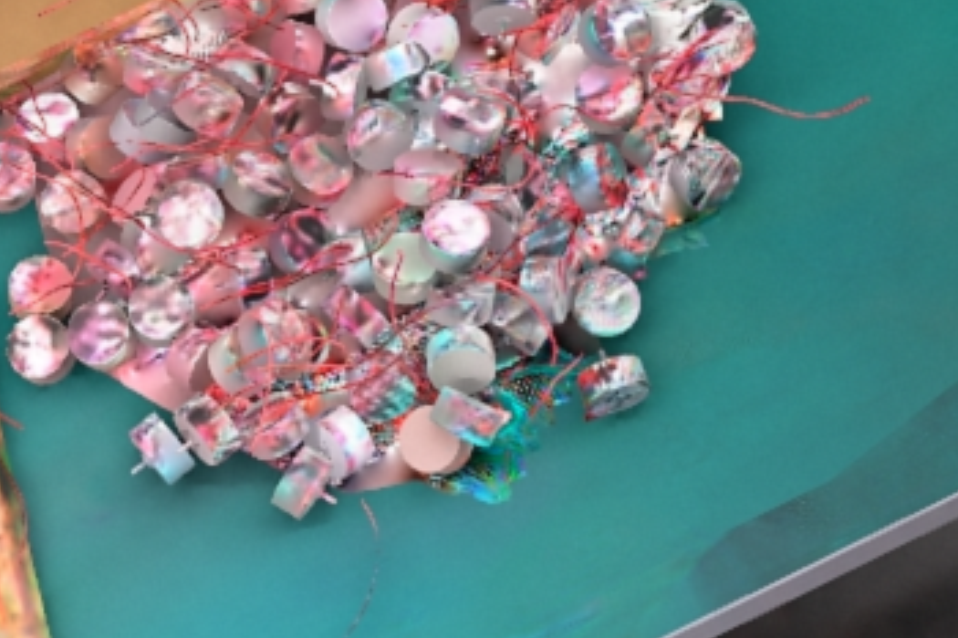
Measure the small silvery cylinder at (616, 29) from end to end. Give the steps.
Actual size ~ 2.7 cm
Edge pixels: (580, 48), (648, 14)
Size in pixels = sqrt((648 - 580)**2 + (48 - 14)**2) = 76 px
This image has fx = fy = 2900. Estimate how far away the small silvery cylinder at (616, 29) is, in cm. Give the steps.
Distance from the camera = focal length * actual size / size in pixels = 2900 * 2.7 / 76 = 103.0 cm
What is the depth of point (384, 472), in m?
1.056
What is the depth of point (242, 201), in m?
1.054
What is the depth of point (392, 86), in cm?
106.3
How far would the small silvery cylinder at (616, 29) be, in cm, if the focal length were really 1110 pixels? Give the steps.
Distance from the camera = focal length * actual size / size in pixels = 1110 * 2.7 / 76 = 39.4 cm
